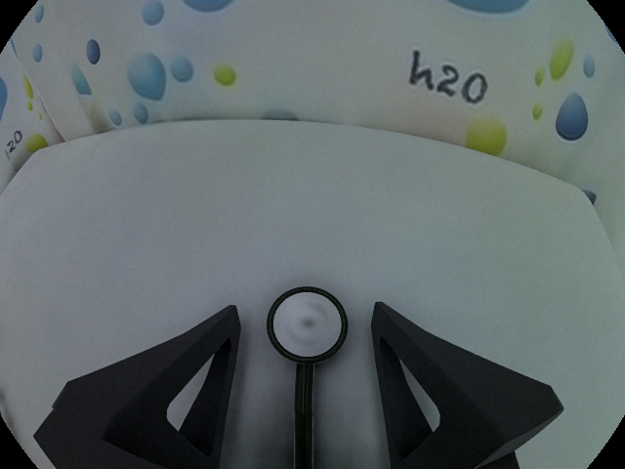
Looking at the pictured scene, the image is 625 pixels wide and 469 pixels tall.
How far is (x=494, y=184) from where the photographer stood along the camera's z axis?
17.7cm

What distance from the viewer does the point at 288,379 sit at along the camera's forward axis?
3.90 inches

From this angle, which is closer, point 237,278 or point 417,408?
point 417,408

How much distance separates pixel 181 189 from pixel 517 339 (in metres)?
0.25

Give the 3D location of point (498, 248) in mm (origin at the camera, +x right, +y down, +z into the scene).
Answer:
(129, 10, 138)

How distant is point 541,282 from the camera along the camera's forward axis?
0.397 ft

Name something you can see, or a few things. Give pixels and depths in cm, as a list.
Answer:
- long black tube [304, 401]: 8.4 cm

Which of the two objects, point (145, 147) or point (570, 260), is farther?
point (145, 147)

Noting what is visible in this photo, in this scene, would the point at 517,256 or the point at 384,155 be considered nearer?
the point at 517,256

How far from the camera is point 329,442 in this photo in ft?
0.27

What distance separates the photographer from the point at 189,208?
15.8 cm

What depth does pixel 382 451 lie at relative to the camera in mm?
78

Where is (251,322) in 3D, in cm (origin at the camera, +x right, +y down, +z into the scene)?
(-3.0, 4.4, 11.5)

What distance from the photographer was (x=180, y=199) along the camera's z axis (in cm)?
16.3

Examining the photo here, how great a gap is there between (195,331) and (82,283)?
13.7cm

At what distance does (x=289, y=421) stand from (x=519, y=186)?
0.26 metres

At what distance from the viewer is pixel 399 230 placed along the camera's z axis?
0.15 metres
